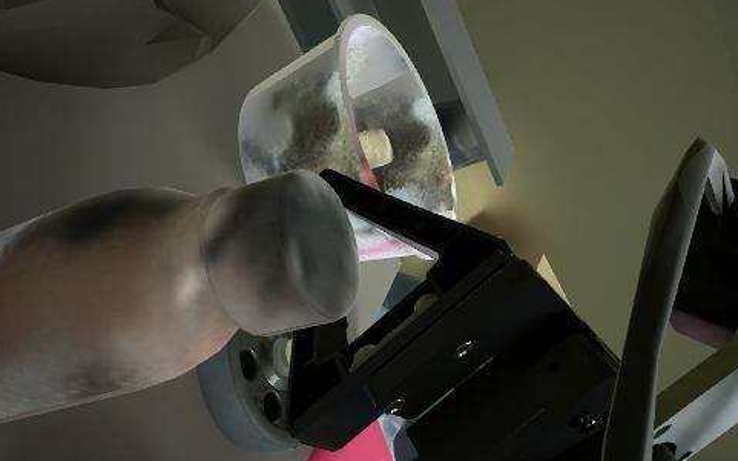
What is the distance between the point at (345, 306) and the capped container at (161, 274), measured point to point? (Unit: inches) A rough figure will do. Return JSON.
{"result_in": 1}
The point at (118, 292) is how far from the camera? (Unit: inches) A rough figure will do. Return JSON.
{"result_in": 5}
Tell me the distance from the camera to the capped container at (161, 274). (Unit: inches) A rough figure will do. Return JSON.
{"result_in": 5}
What distance separates the point at (345, 306) from the camera? (Unit: inches) A rough figure will do. Return JSON.
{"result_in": 5}
What's the camera's distance to the point at (125, 368)? (Unit: inches) A rough figure will do. Return JSON.
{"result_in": 5}
